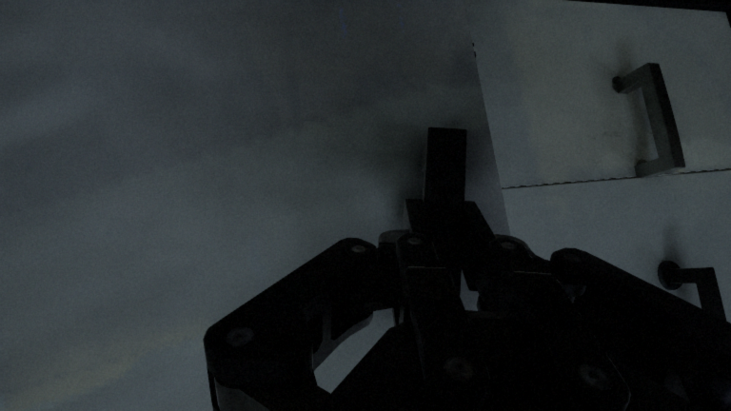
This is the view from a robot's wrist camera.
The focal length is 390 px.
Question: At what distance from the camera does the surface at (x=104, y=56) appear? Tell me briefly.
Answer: 205 mm, roughly.

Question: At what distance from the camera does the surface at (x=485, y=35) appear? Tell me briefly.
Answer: 316 mm, roughly.

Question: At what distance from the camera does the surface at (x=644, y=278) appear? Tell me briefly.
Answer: 308 mm, roughly.

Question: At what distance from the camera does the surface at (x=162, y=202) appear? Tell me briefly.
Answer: 192 mm, roughly.

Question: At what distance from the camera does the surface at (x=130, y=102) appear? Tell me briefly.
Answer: 200 mm, roughly.

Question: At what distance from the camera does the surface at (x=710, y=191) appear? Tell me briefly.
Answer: 344 mm, roughly.

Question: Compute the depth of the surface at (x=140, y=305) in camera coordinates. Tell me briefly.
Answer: Somewhere near 183 mm.

